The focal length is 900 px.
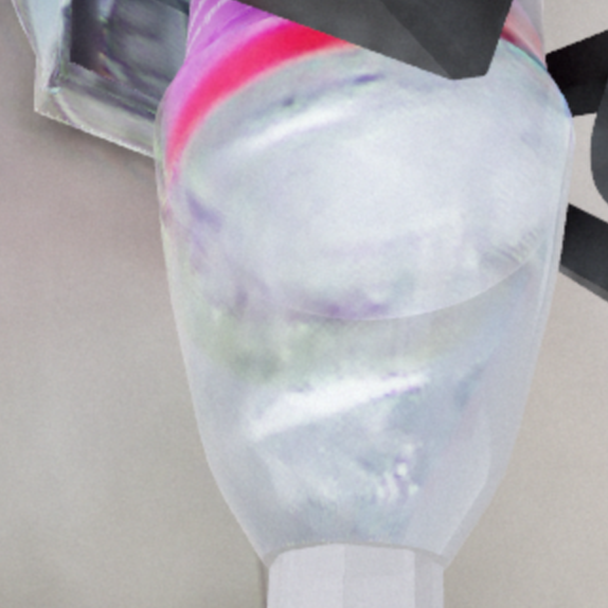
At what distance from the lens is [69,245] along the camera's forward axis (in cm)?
15.7

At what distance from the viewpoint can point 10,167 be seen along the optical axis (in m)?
0.157

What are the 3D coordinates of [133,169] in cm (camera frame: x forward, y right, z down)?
(17.4, -3.2, -2.5)

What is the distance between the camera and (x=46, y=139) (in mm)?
165

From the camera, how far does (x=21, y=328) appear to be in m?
0.144

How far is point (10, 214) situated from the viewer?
0.153 metres

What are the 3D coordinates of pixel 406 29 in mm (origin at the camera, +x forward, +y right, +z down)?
(81, 9, -24)

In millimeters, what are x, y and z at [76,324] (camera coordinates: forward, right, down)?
(151, -37, 4)

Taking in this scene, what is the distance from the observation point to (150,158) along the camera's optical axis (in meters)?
0.178

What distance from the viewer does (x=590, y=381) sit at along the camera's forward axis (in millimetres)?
237

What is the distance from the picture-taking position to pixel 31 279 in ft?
0.491

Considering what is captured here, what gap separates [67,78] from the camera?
0.155 meters
